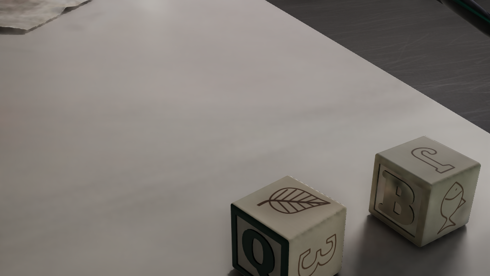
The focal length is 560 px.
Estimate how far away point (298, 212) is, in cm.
19.7
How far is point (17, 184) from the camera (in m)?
0.27
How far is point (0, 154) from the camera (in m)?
0.30
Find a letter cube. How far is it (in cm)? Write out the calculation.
Position in the image: (419, 185)
Opposite edges: (373, 167), (469, 215)
Apparent size = √((469 − 373)² + (215 − 167)²) = 107 px
Actual size ≈ 4.5 cm
Depth = focal length × actual size / apparent size = 560 × 4.5 / 107 = 23.6 cm
